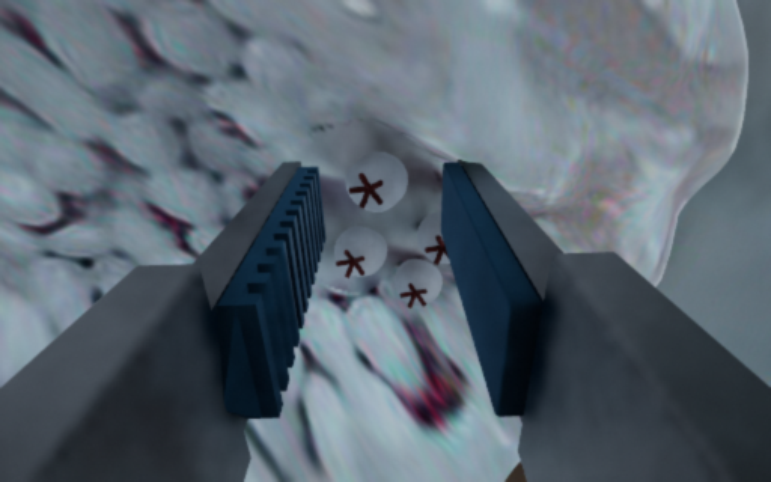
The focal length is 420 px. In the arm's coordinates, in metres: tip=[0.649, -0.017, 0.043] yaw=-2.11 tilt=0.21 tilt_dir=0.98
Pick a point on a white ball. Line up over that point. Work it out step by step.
White ball: pixel (369, 250)
Where the gripper would land: (387, 187)
Gap right in the image ≈ -0.007 m
Gap up in the image ≈ -0.020 m
Image right, in the arm's axes = (cos(yaw), sin(yaw)) = (cos(-2.11), sin(-2.11)) = (-0.513, -0.858)
Image up, in the arm's axes = (-sin(yaw), cos(yaw)) = (0.858, -0.513)
Move = gap right · image right + gap up · image up = -0.007 · (-0.513, -0.858) + (-0.020) · (0.858, -0.513) = (-0.014, 0.016) m
Goal = tip + move = (0.649, -0.017) + (-0.014, 0.016) = (0.635, -0.001) m
Length of the move = √((-0.014)² + 0.016²) = 0.021 m
Lined up before moving (within 0.02 m)? 0.021 ≥ 0.02, so no
